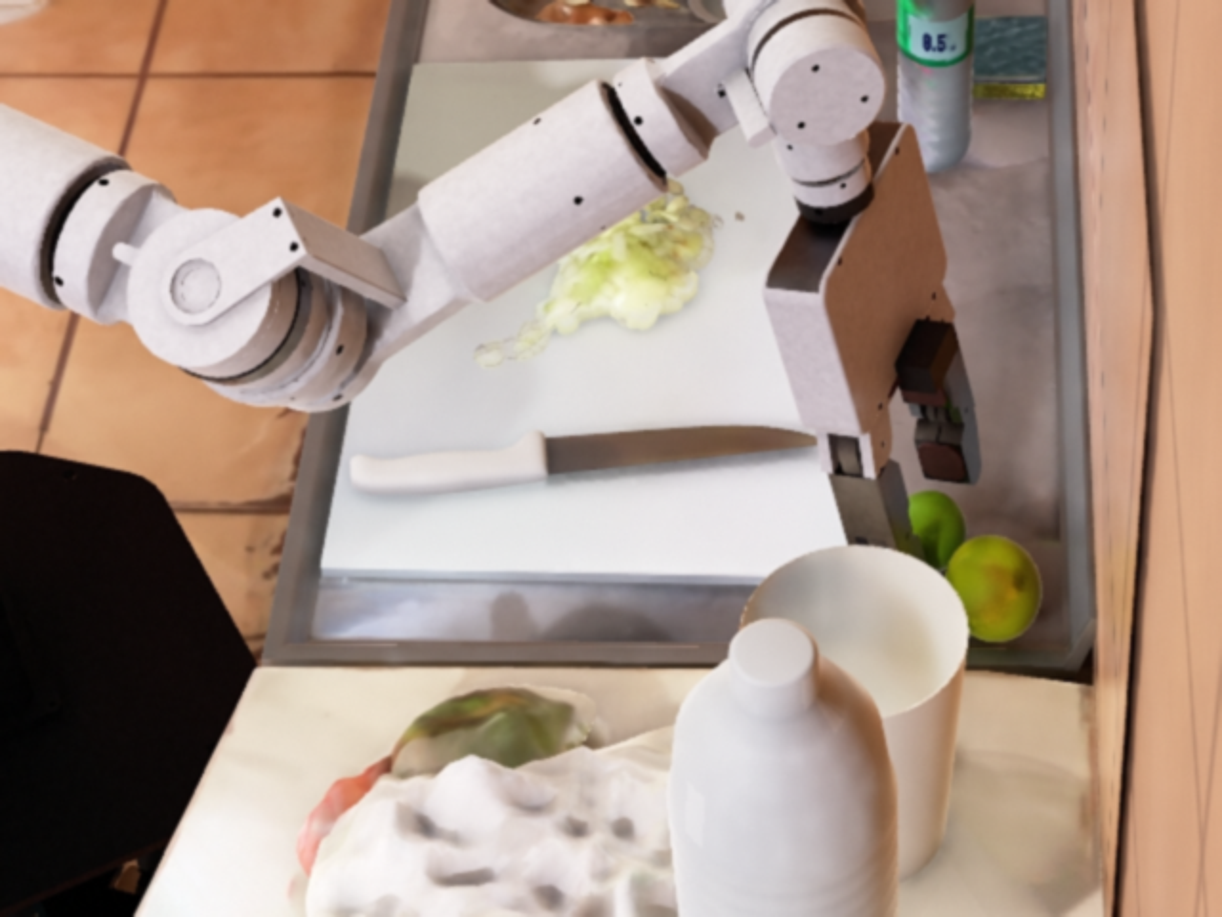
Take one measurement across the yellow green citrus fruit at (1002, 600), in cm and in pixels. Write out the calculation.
Actual size ≈ 6.9 cm
Edges: (976, 537), (1017, 635)
Apparent size = √((1017 − 976)² + (635 − 537)²) = 106 px
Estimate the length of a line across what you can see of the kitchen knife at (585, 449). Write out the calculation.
Actual size ≈ 28.3 cm
Edges: (351, 481), (766, 426)
Apparent size = √((766 − 351)² + (481 − 426)²) = 419 px
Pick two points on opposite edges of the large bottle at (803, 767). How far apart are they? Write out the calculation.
Actual size ≈ 11.4 cm
Edges: (670, 767), (893, 767)
Apparent size = 893 − 670 = 223 px
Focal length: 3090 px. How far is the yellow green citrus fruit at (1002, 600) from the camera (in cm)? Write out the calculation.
Distance = focal length × actual size ÷ apparent size = 3090 × 6.9 ÷ 106 = 201.1 cm
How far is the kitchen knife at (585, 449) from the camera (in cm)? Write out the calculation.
Distance = focal length × actual size ÷ apparent size = 3090 × 28.3 ÷ 419 = 208.7 cm
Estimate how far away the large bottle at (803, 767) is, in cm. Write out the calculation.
Distance = focal length × actual size ÷ apparent size = 3090 × 11.4 ÷ 223 = 158.0 cm
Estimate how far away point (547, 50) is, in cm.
241.4
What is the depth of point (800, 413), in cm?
184.1
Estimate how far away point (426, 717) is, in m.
1.89
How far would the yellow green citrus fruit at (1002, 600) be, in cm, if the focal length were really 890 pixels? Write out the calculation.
Distance = focal length × actual size ÷ apparent size = 890 × 6.9 ÷ 106 = 57.9 cm
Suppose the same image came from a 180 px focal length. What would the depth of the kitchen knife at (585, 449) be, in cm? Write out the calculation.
Distance = focal length × actual size ÷ apparent size = 180 × 28.3 ÷ 419 = 12.2 cm
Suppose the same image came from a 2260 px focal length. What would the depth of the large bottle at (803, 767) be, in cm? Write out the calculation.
Distance = focal length × actual size ÷ apparent size = 2260 × 11.4 ÷ 223 = 115.5 cm
